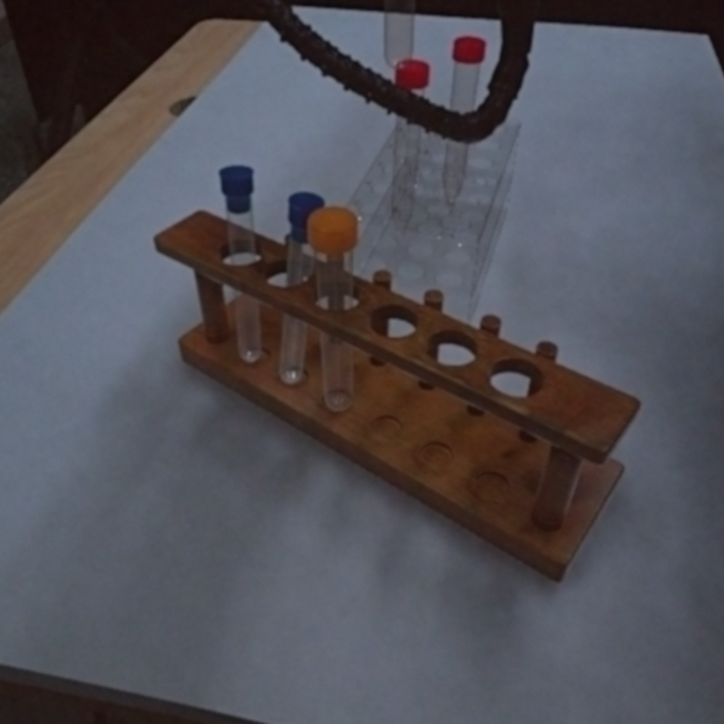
Query: How far off is the brown wooden rack at <467, 465> from whoever took this picture?
A. 0.195 m
B. 1.066 m
C. 0.605 m
D. 0.343 m
Result: D
Query: quick check: the blue capped tube at <290, 343> or the red capped tube at <461, 71> closer to cam?
A. the red capped tube
B. the blue capped tube
Result: B
Query: Which is farther away in this picture, the spot at <495, 261> or the spot at <501, 564>?
A. the spot at <495, 261>
B. the spot at <501, 564>
Result: A
Query: Looking at this photo, what's the depth of the spot at <219, 515>?
A. 0.341 m
B. 0.165 m
C. 0.704 m
D. 1.453 m
Result: A
Query: closer to camera: the spot at <161, 537> or the spot at <25, 171>?
A. the spot at <25, 171>
B. the spot at <161, 537>
Result: B
Query: camera to the spot at <543, 274> distance pls
A. 0.277 m
B. 0.481 m
Result: B
Query: Can you measure the brown wooden rack at <467, 465> to the blue capped tube at <290, 343>?
A. 0.105 m
B. 0.067 m
Result: A
